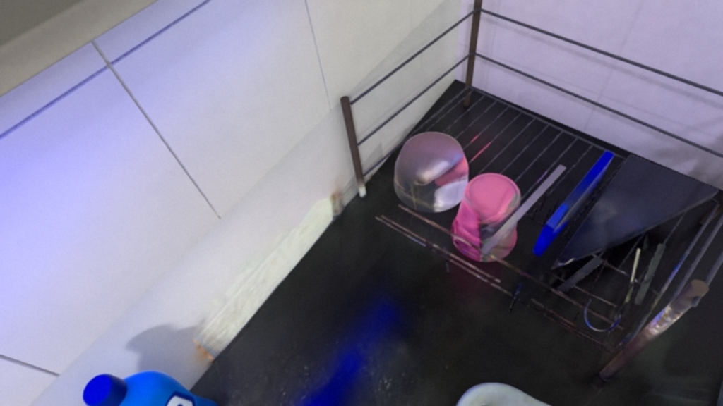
Operator: how far is the dark flat panel at (656, 195) from the transparent bowl at (420, 168) in real life
In centimeters, please.
Robot: 32.1 centimeters
Operator: how far is the dish rack at (539, 193) from the blue rectangular slab at (558, 220) in real life
In centimeters, please.
Robot: 6.3 centimeters
Operator: how far is point (311, 252) from point (630, 350) in real life
In centimeters, please.
Robot: 43.1 centimeters
Operator: how far is point (484, 251) from point (678, 364) in real life
In centimeters, please.
Robot: 30.4 centimeters
Operator: how far is point (640, 342) from point (39, 51) in real life
In centimeters, please.
Robot: 53.1 centimeters
